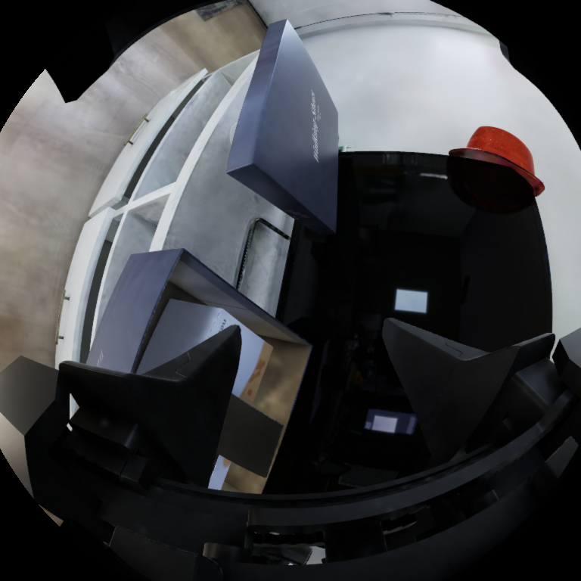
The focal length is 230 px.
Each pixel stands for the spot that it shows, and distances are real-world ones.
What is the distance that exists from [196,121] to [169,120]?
1.104 feet

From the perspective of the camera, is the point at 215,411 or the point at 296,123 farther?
the point at 296,123

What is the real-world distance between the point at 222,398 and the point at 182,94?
27.98 inches

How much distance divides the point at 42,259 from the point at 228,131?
2.257 feet

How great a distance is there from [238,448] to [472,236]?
498 millimetres

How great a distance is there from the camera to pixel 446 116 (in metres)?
0.58

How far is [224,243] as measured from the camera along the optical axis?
353mm

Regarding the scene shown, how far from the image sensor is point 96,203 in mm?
428

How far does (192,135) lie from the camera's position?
1.471 feet

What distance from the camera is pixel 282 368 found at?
14.71 inches

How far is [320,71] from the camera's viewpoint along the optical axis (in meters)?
0.92

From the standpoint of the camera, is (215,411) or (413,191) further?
(413,191)

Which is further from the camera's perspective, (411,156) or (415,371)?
(411,156)

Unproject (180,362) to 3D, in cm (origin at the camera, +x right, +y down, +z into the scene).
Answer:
(-3.5, 2.3, 6.4)

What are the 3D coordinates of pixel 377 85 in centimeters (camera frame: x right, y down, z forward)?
(42.5, -100.4, 74.0)

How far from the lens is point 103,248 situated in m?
0.51

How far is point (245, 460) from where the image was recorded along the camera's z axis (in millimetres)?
176

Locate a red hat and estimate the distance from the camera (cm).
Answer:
[504, 150], 24.8 cm
